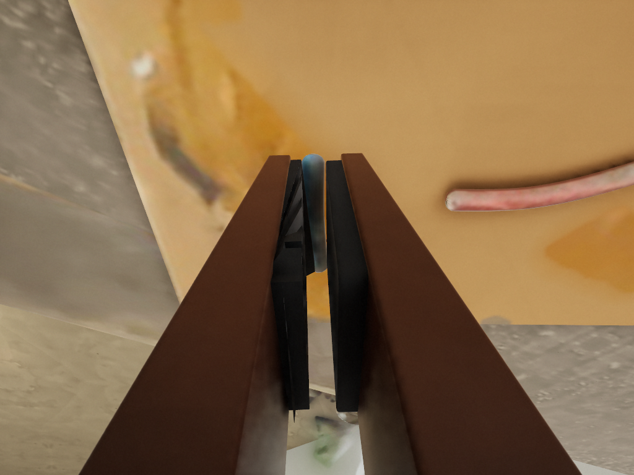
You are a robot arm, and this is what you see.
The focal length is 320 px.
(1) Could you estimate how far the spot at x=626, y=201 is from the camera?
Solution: 130 mm.
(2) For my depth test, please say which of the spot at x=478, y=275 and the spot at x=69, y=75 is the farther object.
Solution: The spot at x=478, y=275.
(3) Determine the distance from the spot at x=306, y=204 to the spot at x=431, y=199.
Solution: 80 mm.
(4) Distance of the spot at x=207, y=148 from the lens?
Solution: 115 mm.
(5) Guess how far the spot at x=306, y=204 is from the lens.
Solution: 64 mm.
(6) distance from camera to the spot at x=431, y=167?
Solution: 120 mm.
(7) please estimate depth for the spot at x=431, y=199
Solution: 128 mm.
